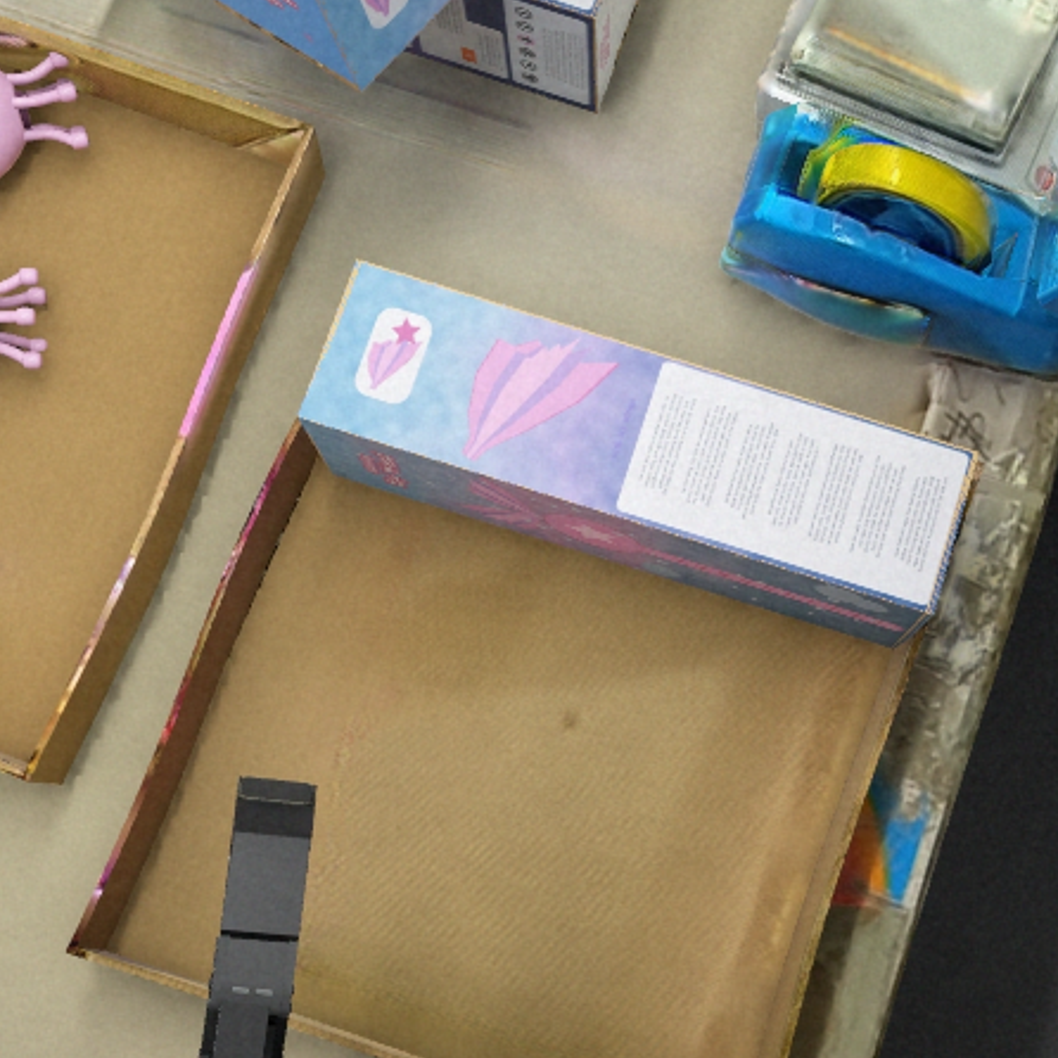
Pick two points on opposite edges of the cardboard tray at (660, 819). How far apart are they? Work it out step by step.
Actual span ≈ 34.9 cm
Edge pixels: (178, 689), (829, 899)
Span in the image = √((829 − 178)² + (899 − 689)²) = 684 px
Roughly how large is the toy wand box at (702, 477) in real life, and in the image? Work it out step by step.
Actual span ≈ 31.8 cm
Edge pixels: (320, 359), (950, 554)
Span in the image = √((950 − 320)² + (554 − 359)²) = 659 px
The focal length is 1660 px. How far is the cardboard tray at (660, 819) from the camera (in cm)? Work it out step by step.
Distance from the camera = focal length × actual span ÷ span in the image = 1660 × 34.9 ÷ 684 = 84.7 cm
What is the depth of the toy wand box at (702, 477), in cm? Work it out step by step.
Distance from the camera = focal length × actual span ÷ span in the image = 1660 × 31.8 ÷ 659 = 80.1 cm
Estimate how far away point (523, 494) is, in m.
0.81
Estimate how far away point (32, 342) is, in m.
0.90
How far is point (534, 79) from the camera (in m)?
0.93
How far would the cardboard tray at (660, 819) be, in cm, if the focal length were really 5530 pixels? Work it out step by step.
Distance from the camera = focal length × actual span ÷ span in the image = 5530 × 34.9 ÷ 684 = 282.2 cm
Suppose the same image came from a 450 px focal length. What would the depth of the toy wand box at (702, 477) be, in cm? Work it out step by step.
Distance from the camera = focal length × actual span ÷ span in the image = 450 × 31.8 ÷ 659 = 21.7 cm
